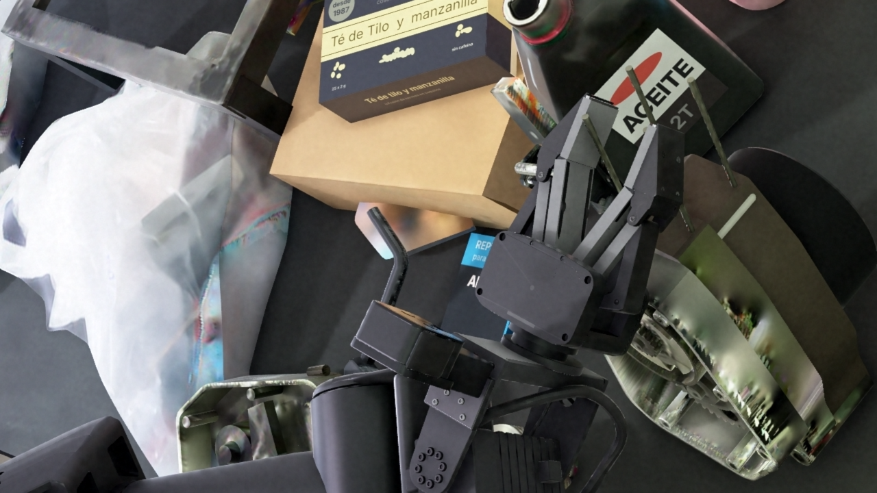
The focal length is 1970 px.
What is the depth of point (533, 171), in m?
1.18
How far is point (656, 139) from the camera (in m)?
1.08
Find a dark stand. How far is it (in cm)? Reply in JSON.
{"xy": [147, 61], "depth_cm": 157.3}
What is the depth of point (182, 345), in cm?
154.5
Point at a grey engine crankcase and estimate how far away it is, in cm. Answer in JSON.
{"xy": [750, 350], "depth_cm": 116.4}
